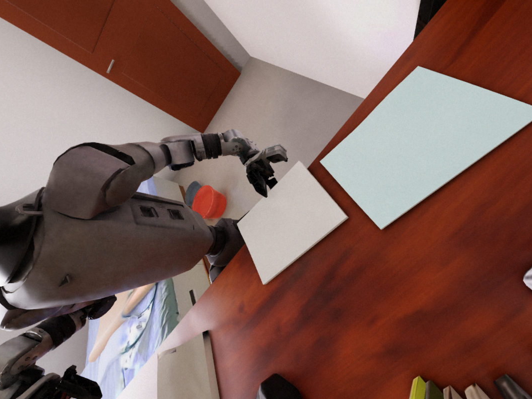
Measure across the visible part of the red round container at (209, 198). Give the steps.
True size ≈ 34.3 cm
Opposite edges: (195, 195), (223, 213)
Size in pixels = √((223 − 195)² + (213 − 195)²) = 33 px
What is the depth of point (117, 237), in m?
0.286
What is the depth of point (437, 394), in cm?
21.2
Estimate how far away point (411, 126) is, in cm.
30.8
